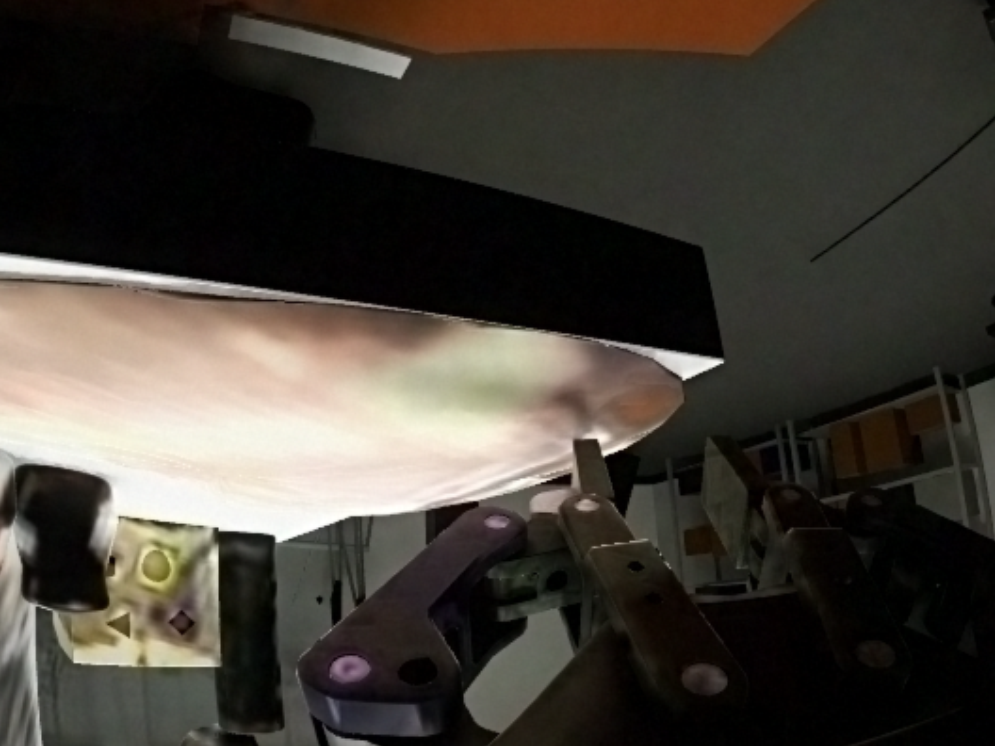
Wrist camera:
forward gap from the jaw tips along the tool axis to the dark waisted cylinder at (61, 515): 3 centimetres.
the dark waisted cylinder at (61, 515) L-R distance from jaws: 25 centimetres left.
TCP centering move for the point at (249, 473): 13 centimetres left; 2 centimetres down.
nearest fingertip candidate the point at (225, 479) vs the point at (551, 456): The point at (551, 456).
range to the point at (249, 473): 20 centimetres.
